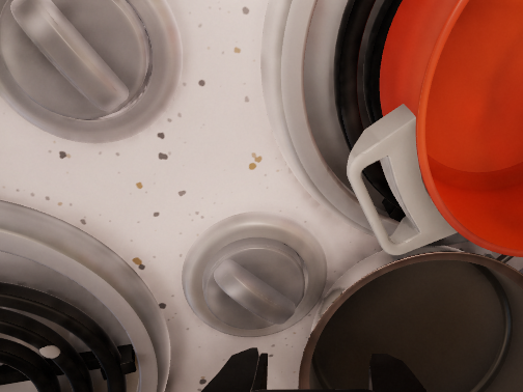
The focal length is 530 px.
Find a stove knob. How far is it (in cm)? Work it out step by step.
Location: (242, 269)
Edges: (202, 283), (304, 283)
Size in the image = 304 − 202 = 102 px
Actual size ≈ 3.7 cm
Distance from the camera = focal length × actual size ÷ size in the image = 530 × 3.7 ÷ 102 = 19.2 cm
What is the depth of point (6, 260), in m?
0.171
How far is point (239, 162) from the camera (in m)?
0.178
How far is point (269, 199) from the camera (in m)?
0.188
